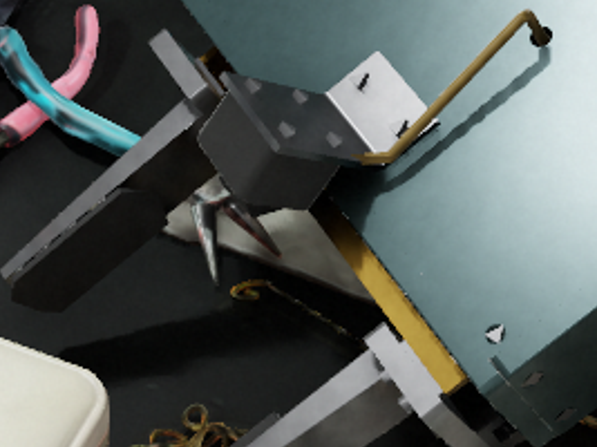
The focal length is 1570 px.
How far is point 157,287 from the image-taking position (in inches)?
18.55

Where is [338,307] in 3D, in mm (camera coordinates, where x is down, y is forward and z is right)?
(25, 472, 12)

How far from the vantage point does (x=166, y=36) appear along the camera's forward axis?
0.422 meters

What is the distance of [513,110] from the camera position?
0.365 metres

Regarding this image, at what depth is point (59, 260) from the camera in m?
0.422

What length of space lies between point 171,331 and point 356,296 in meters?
0.057

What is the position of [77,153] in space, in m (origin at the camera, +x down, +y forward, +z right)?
(-0.023, 0.501, -0.071)

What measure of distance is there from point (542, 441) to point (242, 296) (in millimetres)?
125

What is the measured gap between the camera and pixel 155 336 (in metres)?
0.458

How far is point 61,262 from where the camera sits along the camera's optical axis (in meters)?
0.423

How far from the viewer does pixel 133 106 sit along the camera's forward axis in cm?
51.8

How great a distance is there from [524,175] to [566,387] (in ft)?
0.161

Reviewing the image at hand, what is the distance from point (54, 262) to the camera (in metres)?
0.421
